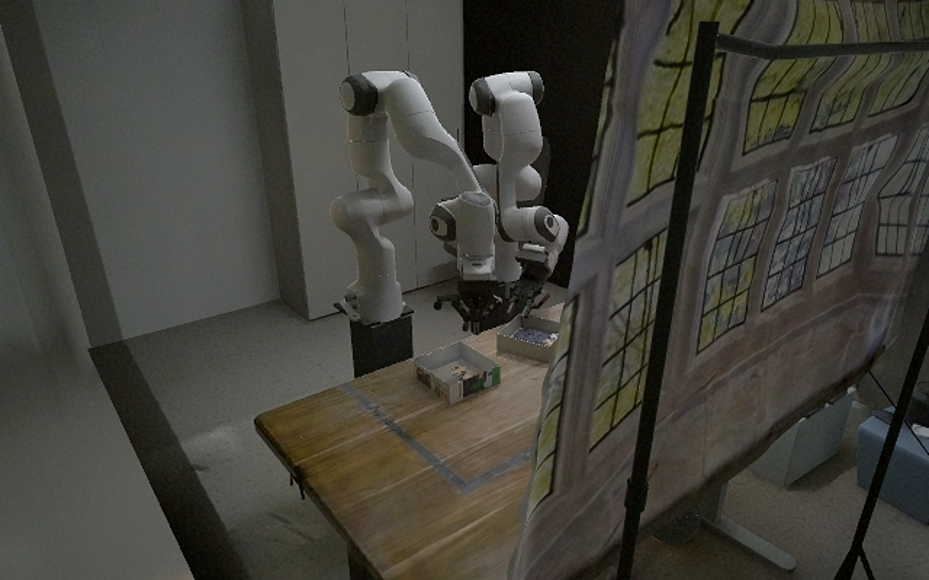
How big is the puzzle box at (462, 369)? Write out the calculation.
True span ≈ 18.2 cm
Edges: (422, 385), (491, 359)
Span in the image = √((491 - 422)² + (385 - 359)²) = 74 px
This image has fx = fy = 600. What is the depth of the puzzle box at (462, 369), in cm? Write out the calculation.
Depth = focal length × true span / span in the image = 600 × 18.2 / 74 = 147.6 cm
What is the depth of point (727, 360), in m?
1.121
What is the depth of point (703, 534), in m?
2.168
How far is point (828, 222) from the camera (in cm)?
122.9
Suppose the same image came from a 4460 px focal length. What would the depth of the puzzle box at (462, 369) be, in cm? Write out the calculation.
Depth = focal length × true span / span in the image = 4460 × 18.2 / 74 = 1096.9 cm
